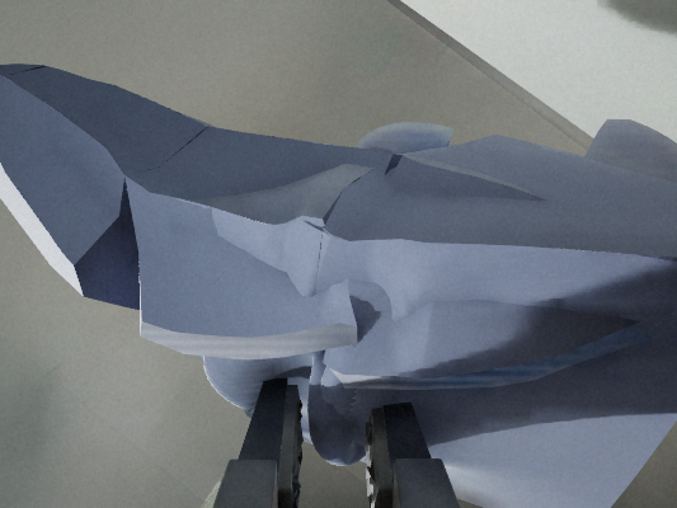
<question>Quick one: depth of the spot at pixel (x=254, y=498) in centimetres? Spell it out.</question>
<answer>Thirteen centimetres.</answer>
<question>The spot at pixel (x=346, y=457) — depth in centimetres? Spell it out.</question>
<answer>Eighteen centimetres.</answer>
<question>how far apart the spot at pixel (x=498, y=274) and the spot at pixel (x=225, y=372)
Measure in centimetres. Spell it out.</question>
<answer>Six centimetres.</answer>
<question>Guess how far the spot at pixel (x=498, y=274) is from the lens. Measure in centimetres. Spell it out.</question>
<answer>Fifteen centimetres.</answer>
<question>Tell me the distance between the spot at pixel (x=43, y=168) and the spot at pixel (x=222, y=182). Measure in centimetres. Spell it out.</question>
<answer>Four centimetres.</answer>
